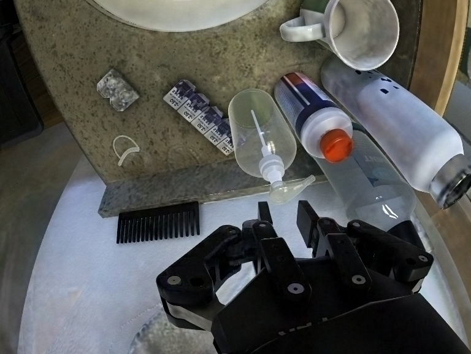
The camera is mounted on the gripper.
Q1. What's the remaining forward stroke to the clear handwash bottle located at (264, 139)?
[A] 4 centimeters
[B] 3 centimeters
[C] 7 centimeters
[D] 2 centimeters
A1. C

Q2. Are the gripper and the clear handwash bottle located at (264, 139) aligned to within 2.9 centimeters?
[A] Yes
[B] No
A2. B

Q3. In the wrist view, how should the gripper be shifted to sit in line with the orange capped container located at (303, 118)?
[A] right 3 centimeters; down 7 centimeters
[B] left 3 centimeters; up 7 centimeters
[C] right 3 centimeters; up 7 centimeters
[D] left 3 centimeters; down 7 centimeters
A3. C

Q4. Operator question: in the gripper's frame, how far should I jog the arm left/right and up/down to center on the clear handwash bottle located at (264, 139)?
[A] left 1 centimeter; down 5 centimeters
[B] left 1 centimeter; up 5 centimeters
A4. B

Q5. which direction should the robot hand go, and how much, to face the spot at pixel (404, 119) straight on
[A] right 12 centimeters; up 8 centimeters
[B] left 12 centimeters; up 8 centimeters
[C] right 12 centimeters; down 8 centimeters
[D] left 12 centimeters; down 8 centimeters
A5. A

